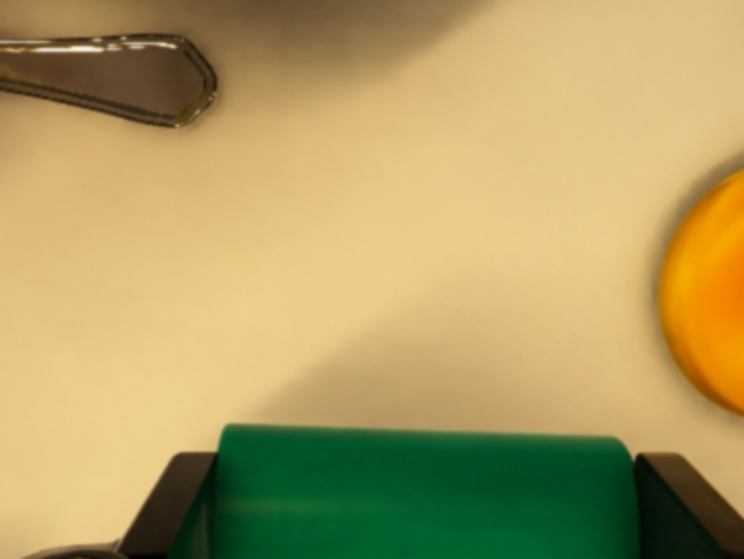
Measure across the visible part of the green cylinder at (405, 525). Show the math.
Physical span ≈ 5.8 cm
Opposite edges: (213, 522), (638, 529)
Span in pixels = √((638 − 213)² + (529 − 522)²) = 425 px
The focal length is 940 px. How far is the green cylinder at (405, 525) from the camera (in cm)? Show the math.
Depth = focal length × physical span / span in pixels = 940 × 5.8 / 425 = 12.8 cm
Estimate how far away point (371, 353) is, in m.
0.260
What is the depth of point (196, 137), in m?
0.243
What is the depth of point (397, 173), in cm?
24.7
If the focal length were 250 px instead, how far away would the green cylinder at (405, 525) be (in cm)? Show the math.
Depth = focal length × physical span / span in pixels = 250 × 5.8 / 425 = 3.4 cm
